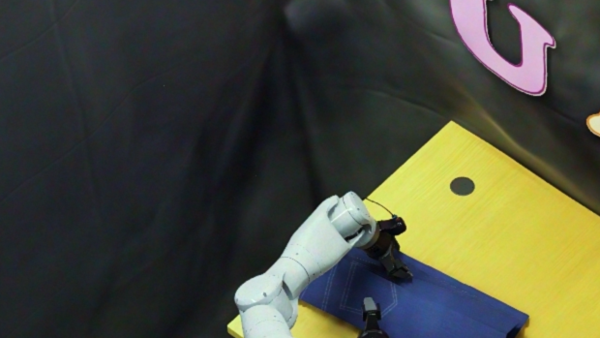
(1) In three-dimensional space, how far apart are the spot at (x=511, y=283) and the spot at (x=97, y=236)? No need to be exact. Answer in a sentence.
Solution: Taking depth into account, the spot at (x=511, y=283) and the spot at (x=97, y=236) are 0.9 metres apart.
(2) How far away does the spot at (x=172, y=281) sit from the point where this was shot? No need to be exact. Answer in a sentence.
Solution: The image puts the spot at (x=172, y=281) at a depth of 4.9 metres.
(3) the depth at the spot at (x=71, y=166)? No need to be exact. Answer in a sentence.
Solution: In camera coordinates, the spot at (x=71, y=166) has a depth of 4.3 metres.
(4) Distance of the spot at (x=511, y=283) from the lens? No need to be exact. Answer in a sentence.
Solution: The camera sees the spot at (x=511, y=283) at a depth of 4.5 metres.
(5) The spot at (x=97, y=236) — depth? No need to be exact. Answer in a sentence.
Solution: The range from the camera to the spot at (x=97, y=236) is 4.5 metres.
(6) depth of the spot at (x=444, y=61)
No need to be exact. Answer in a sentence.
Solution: The depth of the spot at (x=444, y=61) is 4.6 metres.
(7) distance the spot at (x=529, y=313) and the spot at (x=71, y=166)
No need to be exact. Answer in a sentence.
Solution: Measured in 3D, the distance from the spot at (x=529, y=313) to the spot at (x=71, y=166) is 1.1 metres.
